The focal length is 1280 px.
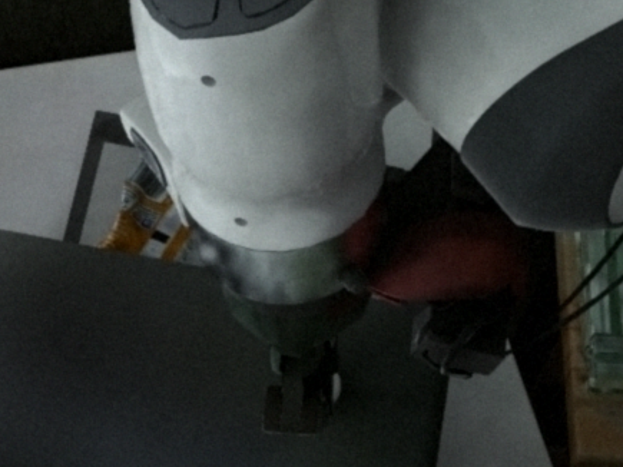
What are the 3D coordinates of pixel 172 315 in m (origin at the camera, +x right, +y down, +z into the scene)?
(-0.081, 0.049, 0.766)

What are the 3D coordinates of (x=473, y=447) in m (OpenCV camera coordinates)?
(0.122, 0.162, 0.952)

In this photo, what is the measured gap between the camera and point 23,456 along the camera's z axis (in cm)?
71.8

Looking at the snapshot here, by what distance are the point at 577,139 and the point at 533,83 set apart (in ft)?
0.082

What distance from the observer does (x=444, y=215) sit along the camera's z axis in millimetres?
568

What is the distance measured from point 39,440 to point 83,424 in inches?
0.99

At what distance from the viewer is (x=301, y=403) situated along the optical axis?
62.6cm

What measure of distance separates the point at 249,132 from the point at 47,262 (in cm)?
35.9

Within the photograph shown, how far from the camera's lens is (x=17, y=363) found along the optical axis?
0.746 m

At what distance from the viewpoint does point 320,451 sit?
0.728 metres

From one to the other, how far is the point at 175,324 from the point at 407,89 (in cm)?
31.3

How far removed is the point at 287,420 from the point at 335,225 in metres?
0.144

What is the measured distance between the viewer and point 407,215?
57.4 cm

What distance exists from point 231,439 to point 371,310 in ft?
0.385

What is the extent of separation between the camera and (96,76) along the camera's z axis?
1.100m

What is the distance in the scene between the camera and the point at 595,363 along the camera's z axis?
0.959m

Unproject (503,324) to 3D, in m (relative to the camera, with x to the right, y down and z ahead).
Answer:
(0.084, 0.039, 0.553)

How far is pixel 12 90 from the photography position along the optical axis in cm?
108.8
